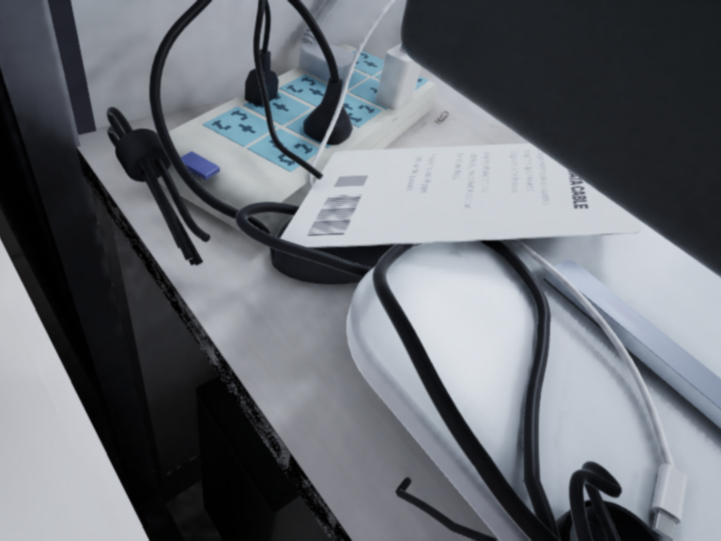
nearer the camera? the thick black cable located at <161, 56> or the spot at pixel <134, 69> The thick black cable located at <161, 56>.
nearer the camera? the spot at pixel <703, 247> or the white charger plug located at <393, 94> The spot at pixel <703, 247>.
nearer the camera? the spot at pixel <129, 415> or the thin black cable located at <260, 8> The thin black cable located at <260, 8>.
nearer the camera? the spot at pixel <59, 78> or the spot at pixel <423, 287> The spot at pixel <423, 287>.
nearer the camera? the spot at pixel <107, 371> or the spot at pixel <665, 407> The spot at pixel <665, 407>.
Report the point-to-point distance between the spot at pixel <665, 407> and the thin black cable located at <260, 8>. Around 29.9 cm.
